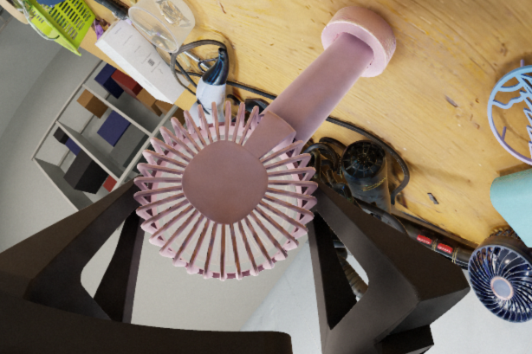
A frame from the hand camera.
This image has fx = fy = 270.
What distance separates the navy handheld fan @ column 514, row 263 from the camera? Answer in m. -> 0.155 m
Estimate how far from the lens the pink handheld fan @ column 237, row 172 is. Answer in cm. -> 9.3 cm
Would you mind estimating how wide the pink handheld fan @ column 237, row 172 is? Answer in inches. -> 2.6 in
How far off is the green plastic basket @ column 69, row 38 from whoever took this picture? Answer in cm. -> 35.8 cm
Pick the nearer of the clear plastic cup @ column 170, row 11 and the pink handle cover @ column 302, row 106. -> the pink handle cover
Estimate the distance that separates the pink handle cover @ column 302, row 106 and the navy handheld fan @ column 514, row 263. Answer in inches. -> 10.6 in
